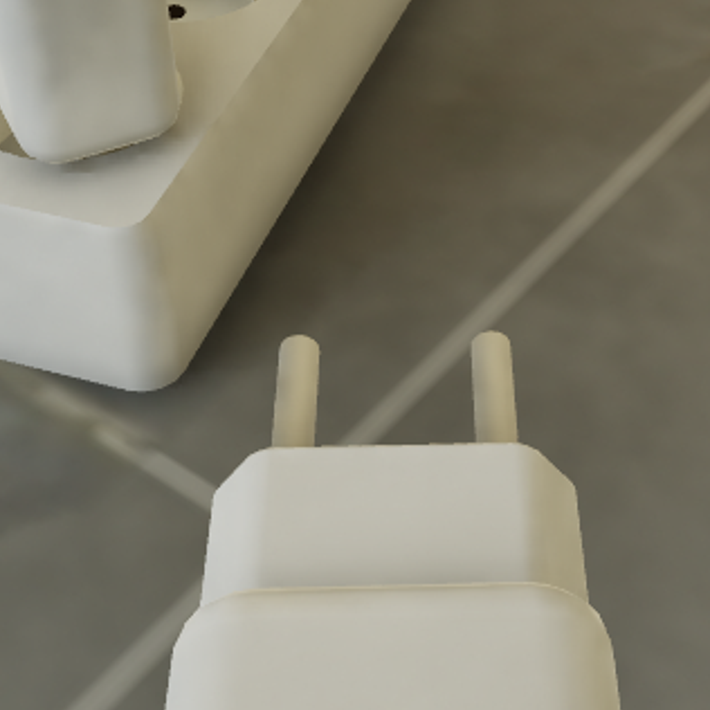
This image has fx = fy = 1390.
Let me know the depth of pixel (394,389). I need it in inches. Just the number. 9.5
Let me know the depth of pixel (356,32). I need it in inches. Just the number. 11.5
Let me know the depth of pixel (264,488). I need it in inches. Just the number. 4.5
